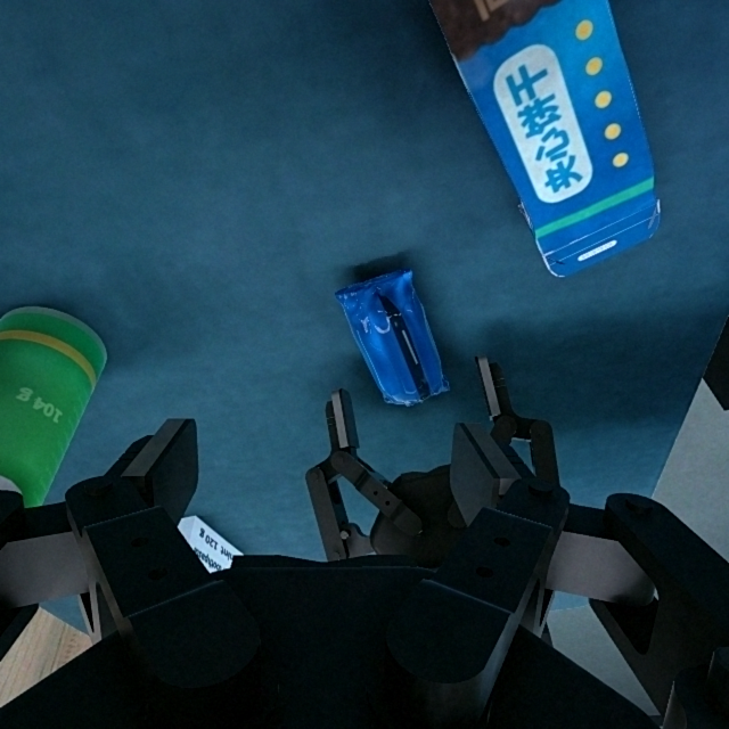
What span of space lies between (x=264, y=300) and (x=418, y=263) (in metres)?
0.10

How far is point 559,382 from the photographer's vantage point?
381mm

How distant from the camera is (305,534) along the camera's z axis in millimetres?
535

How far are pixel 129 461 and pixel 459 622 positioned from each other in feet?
0.31

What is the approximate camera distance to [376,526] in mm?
307

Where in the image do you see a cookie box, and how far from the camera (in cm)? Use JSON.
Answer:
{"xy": [600, 209], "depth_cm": 22.9}

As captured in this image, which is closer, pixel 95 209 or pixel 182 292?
pixel 95 209

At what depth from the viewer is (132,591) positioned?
0.07m

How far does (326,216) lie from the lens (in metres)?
0.28

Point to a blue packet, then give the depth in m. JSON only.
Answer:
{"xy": [392, 341], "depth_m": 0.290}

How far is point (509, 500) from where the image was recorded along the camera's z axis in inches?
4.20

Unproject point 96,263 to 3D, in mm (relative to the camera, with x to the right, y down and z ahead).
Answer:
(-152, -57, 298)

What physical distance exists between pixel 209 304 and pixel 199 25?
0.15 meters

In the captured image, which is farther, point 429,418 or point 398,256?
point 429,418

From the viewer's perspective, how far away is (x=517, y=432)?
0.990 feet

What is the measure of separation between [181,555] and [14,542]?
0.135ft

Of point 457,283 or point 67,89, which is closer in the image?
point 67,89

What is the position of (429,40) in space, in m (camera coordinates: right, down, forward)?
(0.028, -0.138, 0.224)

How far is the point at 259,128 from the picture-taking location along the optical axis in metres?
0.25
